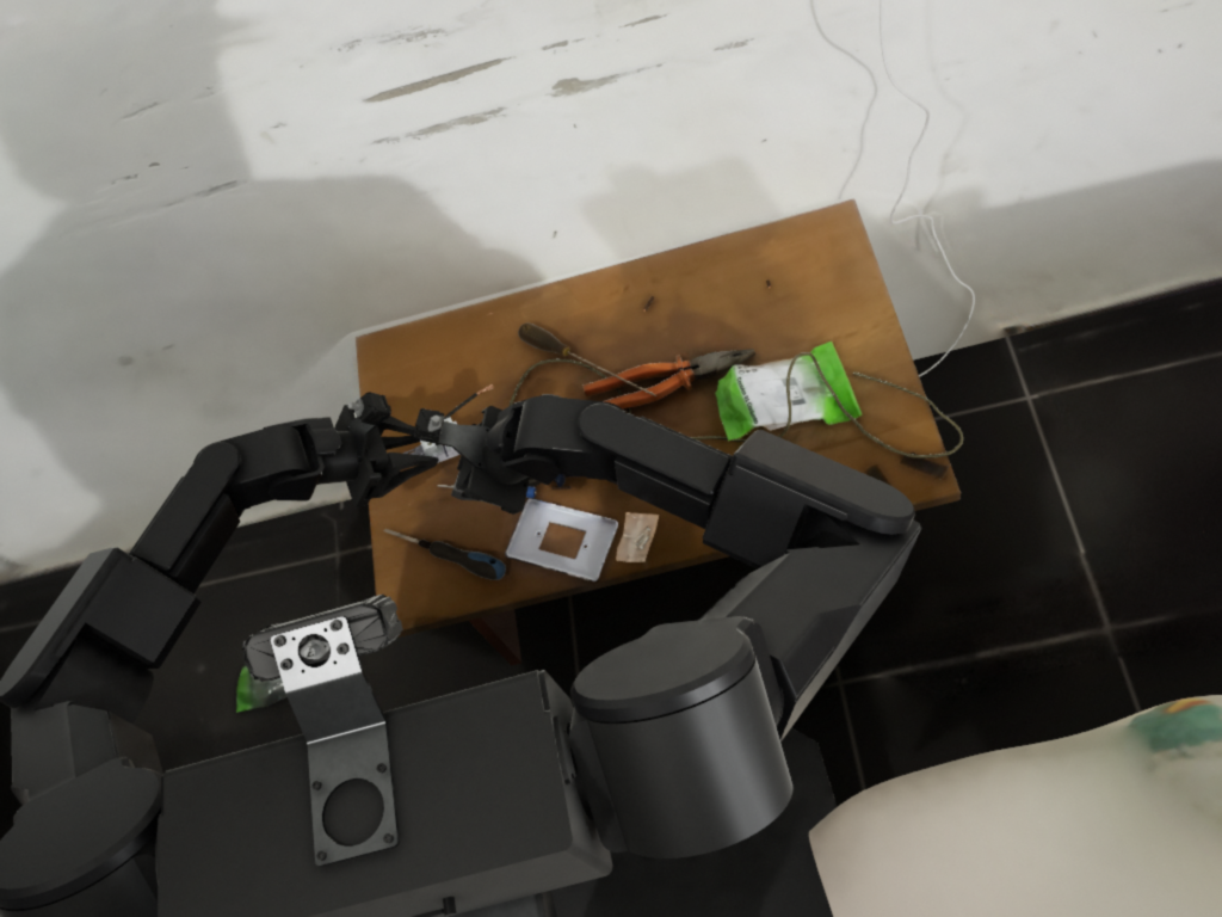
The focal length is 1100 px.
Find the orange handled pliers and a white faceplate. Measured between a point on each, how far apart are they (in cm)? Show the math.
Orange handled pliers: pixel (693, 370), depth ≈ 134.6 cm
White faceplate: pixel (518, 551), depth ≈ 129.7 cm
Gap in the image plane ≈ 30.3 cm
Depth gap = 134.6 − 129.7 = 4.9 cm
Distance = √(gap in the image plane² + depth gap²) = √(30.3² + 4.9²) = 30.7 cm
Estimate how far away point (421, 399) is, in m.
1.428
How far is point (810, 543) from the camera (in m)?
0.988
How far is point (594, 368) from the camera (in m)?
1.396
